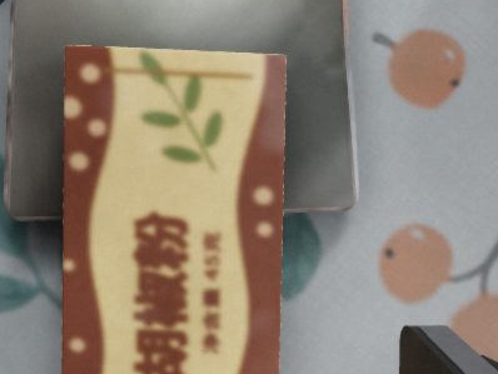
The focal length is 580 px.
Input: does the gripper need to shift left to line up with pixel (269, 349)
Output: nope
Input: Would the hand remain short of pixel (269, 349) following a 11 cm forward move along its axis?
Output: nope
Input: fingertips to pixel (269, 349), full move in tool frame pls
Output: 2.2 cm right, then 1.5 cm down, then 4.4 cm forward
